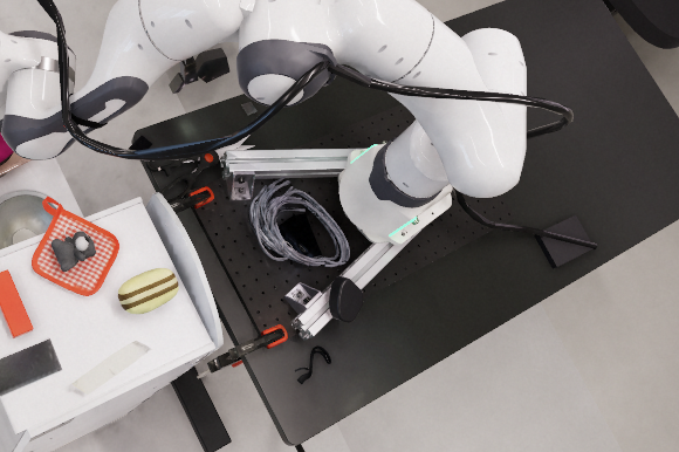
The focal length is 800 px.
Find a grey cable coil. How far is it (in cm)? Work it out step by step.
Location: (299, 230)
Edge pixels: (257, 194), (330, 266)
Apparent span = sqrt((330 - 257)^2 + (266 - 194)^2) = 103 px
True span ≈ 17.9 cm
Distance = focal length * true span / apparent span = 800 * 17.9 / 103 = 139.0 cm
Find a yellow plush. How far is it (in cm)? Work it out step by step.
Location: (144, 286)
Edge pixels: (120, 304), (175, 277)
Apparent span = sqrt((175 - 120)^2 + (304 - 277)^2) = 61 px
True span ≈ 8.6 cm
Distance = focal length * true span / apparent span = 800 * 8.6 / 61 = 112.8 cm
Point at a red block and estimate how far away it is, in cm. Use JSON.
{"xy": [12, 298], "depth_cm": 108.9}
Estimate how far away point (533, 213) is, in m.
1.601
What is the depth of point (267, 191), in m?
1.403
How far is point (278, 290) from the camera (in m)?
1.358
